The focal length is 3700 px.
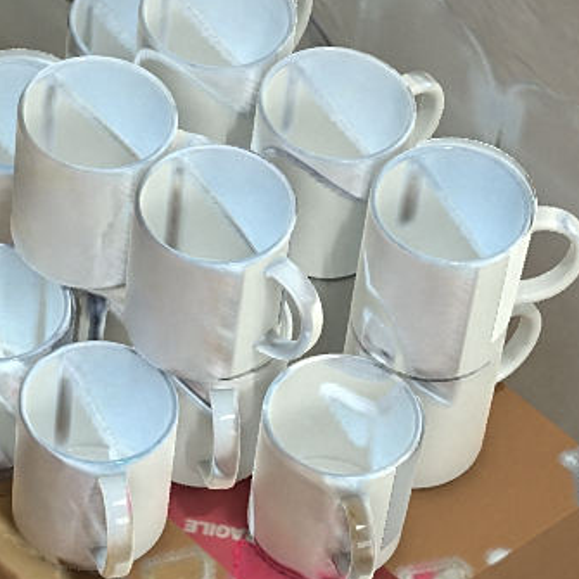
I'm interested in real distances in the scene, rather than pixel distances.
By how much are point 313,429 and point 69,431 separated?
128mm

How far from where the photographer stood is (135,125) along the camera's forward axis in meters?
1.915

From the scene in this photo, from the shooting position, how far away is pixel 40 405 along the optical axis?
6.242 feet

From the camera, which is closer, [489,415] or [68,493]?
[68,493]

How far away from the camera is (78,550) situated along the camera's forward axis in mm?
1892

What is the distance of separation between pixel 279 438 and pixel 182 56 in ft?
0.718

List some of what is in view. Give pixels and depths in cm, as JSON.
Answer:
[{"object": "mug", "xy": [443, 203], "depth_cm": 190.1}]

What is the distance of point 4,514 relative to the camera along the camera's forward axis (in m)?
1.928

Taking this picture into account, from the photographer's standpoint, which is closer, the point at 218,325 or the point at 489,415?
the point at 218,325

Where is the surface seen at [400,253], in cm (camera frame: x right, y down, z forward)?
(5.5, -1.8, 182.7)

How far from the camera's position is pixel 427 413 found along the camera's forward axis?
75.25 inches

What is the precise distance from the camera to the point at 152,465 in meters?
1.857

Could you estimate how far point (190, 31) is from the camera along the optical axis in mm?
1978

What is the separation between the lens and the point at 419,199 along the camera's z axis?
1.897 m

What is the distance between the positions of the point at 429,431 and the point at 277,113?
0.183 m

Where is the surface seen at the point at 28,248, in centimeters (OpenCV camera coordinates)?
(-13.4, -2.1, 190.2)

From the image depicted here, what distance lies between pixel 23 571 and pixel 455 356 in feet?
0.818
